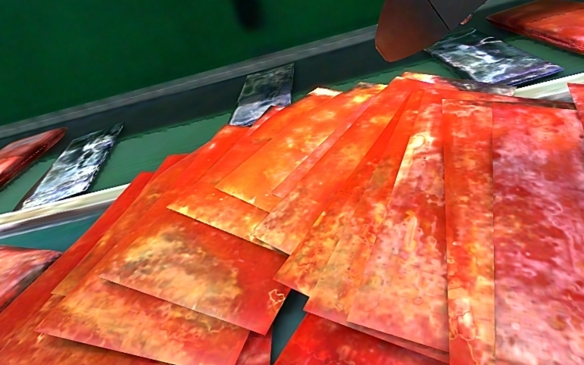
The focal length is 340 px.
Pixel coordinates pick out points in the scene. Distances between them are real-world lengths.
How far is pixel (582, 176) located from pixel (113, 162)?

~47.7 centimetres.

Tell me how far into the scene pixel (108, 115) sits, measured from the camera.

~65.1 centimetres.

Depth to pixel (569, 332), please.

~10.4 centimetres.

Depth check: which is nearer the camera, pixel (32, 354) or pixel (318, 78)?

Pixel (32, 354).

